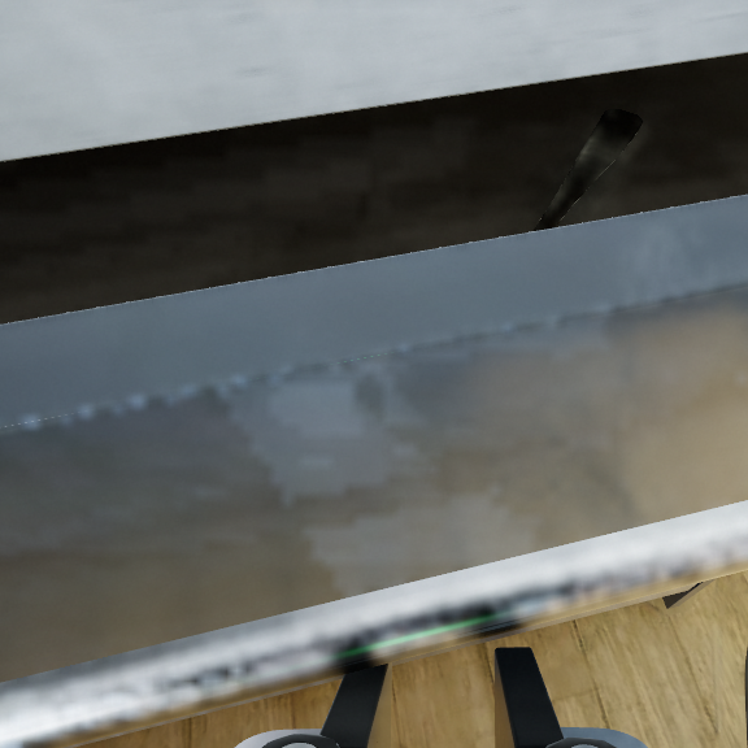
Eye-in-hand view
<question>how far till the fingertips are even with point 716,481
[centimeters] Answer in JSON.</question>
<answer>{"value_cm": 6}</answer>
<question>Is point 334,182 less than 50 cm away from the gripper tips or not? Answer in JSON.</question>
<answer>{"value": true}</answer>
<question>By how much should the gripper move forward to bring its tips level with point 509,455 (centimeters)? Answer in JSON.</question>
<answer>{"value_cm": 1}</answer>
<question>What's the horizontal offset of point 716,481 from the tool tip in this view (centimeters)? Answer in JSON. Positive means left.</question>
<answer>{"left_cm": -8}</answer>
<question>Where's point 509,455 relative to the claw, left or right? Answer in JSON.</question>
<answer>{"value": "right"}</answer>
